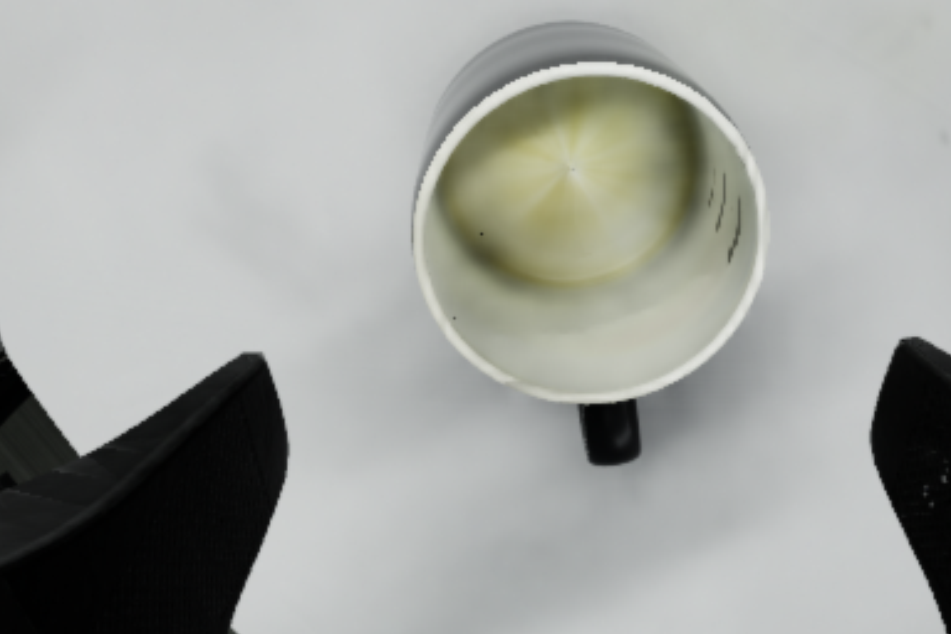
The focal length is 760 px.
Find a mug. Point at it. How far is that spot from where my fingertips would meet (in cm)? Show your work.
Where the fingertips would meet: pixel (577, 407), depth ≈ 11.9 cm
Mug: pixel (622, 219), depth ≈ 25.5 cm
Ahead = object depth − fingertip depth = 25.5 − 11.9 = 13.6 cm
Right of the fingertips ≈ 1.5 cm
Down from the fingertips ≈ -3.5 cm
Total distance = √(ahead² + right² + down²) = √(13.6² + 1.5² + (-3.5)²) = 14.1 cm
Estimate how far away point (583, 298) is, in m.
0.26
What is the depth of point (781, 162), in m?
0.26
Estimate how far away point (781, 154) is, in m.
0.26
